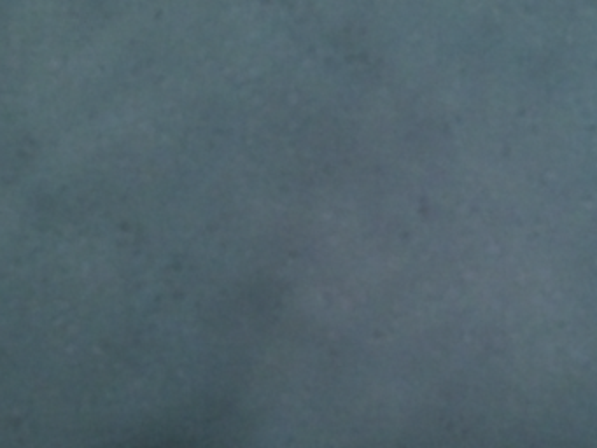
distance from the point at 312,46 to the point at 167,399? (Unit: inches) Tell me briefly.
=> About 2.8 inches, straight-line.
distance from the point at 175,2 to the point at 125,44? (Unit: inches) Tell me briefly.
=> About 0.5 inches, straight-line.
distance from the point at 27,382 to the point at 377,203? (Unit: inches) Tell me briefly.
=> About 2.9 inches, straight-line.
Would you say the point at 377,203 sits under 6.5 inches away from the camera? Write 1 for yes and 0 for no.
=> 1
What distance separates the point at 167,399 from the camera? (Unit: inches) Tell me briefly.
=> Around 3.9 inches.
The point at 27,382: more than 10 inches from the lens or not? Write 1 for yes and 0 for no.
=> 0
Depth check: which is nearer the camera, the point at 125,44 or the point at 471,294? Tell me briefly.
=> The point at 471,294 is closer.
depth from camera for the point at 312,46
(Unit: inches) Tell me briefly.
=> That's 3.9 inches.
